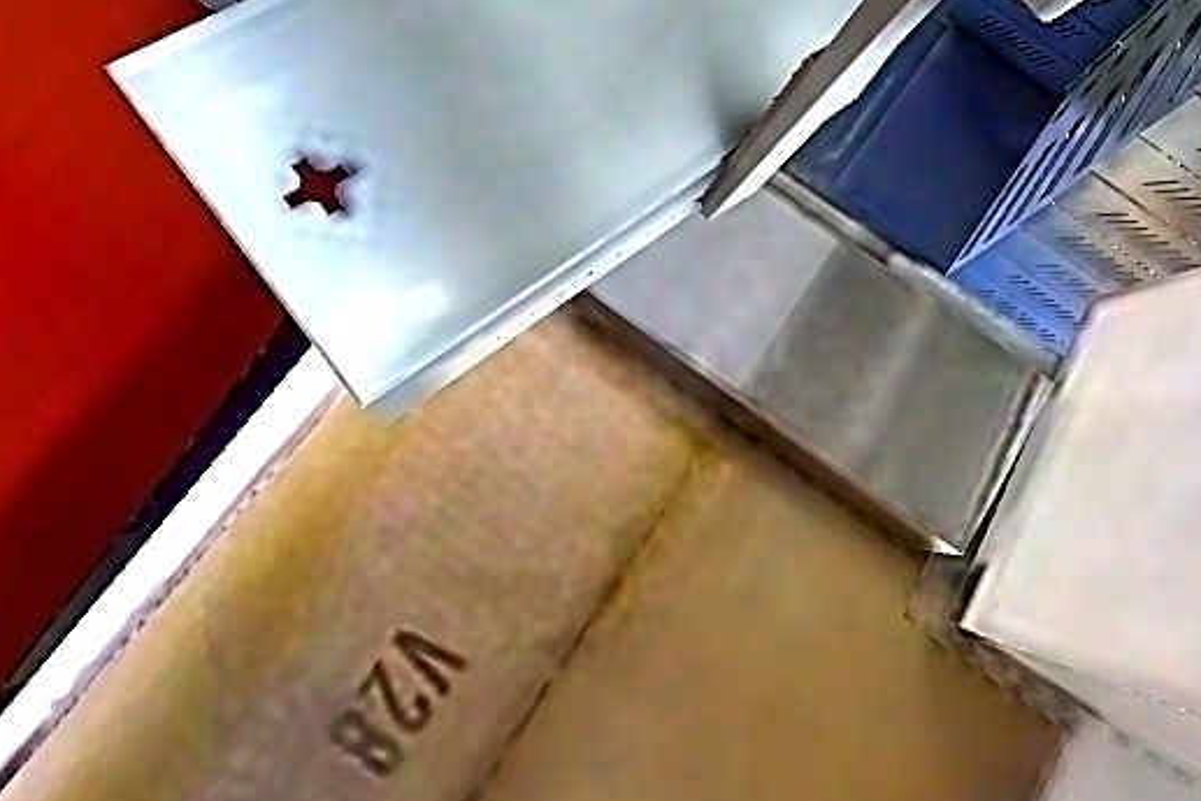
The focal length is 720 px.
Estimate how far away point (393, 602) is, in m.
0.26
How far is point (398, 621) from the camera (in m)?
0.26
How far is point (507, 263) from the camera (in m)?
0.16
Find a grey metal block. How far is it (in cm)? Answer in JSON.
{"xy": [835, 330], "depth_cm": 26.2}
